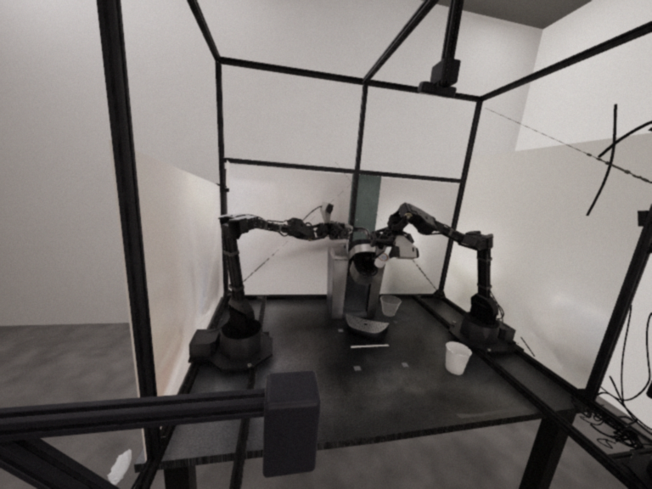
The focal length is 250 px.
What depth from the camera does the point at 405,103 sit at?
7.197ft

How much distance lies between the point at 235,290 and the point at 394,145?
2042mm

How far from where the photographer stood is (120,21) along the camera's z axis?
0.346 meters

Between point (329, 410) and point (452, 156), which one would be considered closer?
point (329, 410)

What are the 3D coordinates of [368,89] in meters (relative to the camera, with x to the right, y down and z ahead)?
(0.364, -1.316, 2.115)

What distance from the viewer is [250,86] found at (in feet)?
6.423

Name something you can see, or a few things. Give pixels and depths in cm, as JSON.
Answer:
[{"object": "white cup", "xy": [459, 350], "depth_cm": 85.9}]

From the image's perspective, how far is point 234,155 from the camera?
2.054 m

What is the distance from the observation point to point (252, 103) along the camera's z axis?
6.524 ft

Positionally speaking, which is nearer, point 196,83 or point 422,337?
point 422,337

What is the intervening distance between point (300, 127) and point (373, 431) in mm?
2093

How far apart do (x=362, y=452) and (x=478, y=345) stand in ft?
2.804

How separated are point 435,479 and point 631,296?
1.144m

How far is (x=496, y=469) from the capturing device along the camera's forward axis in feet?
4.092

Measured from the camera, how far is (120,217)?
0.389m

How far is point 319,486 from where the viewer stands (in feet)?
3.675

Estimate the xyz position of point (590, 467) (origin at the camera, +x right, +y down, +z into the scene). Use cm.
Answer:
(137.0, 115.5, 129.0)

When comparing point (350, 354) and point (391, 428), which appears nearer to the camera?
point (391, 428)
